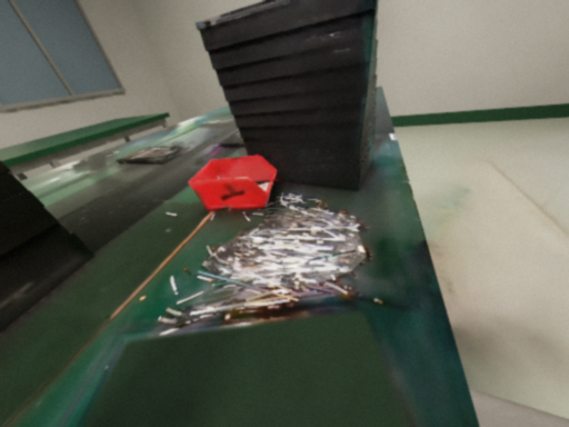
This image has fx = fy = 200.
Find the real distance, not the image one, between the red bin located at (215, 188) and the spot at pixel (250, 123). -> 14.7cm.
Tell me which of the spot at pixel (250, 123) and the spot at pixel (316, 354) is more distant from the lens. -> The spot at pixel (250, 123).
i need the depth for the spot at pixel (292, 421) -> 14.5cm.
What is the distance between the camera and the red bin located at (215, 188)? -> 35.6cm.
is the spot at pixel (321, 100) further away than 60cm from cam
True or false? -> False.
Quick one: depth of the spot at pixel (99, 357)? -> 20.2cm.
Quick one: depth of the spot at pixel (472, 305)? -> 87.6cm.
